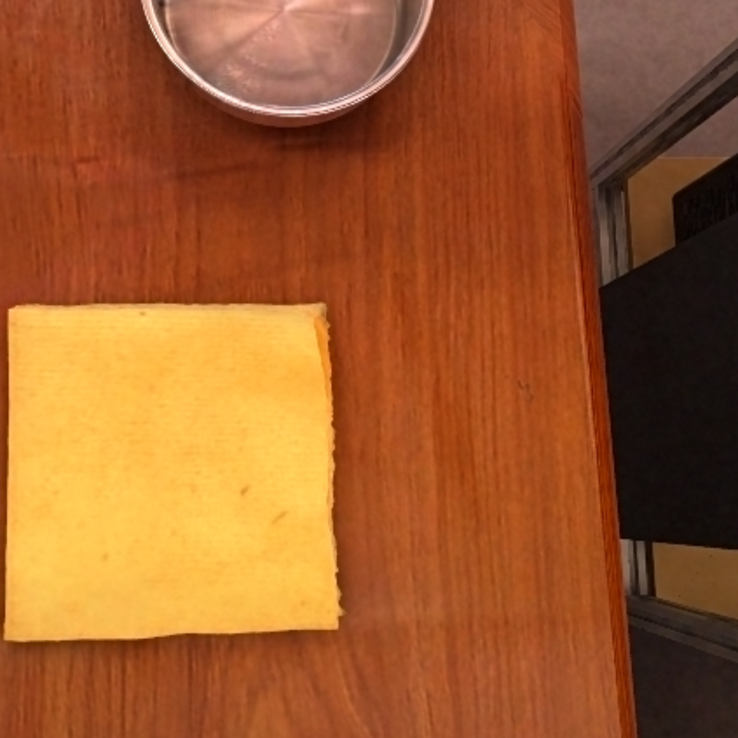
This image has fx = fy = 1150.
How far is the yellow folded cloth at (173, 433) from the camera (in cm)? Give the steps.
Actual span ~ 10.5 cm
Opposite edges: (173, 303), (175, 634)
Span in pixels = sqrt((175 - 173)**2 + (634 - 303)**2) = 331 px
Distance from the camera = focal length * actual span / span in pixels = 1150 * 10.5 / 331 = 36.5 cm
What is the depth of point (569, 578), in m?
0.380
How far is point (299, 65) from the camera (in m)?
0.402
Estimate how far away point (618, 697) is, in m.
0.374
